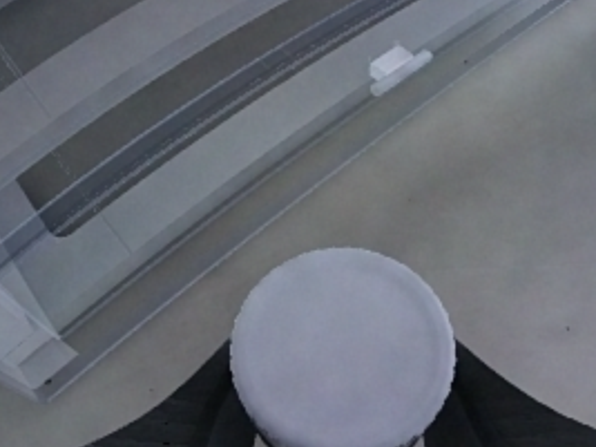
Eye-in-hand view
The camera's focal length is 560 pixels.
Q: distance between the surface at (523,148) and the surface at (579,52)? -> 8.0 centimetres
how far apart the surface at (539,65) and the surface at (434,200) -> 10.1 centimetres
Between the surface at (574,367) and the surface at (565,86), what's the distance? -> 13.8 centimetres
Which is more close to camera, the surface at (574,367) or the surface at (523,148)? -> the surface at (574,367)
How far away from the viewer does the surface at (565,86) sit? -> 24.2 centimetres
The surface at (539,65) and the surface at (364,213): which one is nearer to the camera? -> the surface at (364,213)
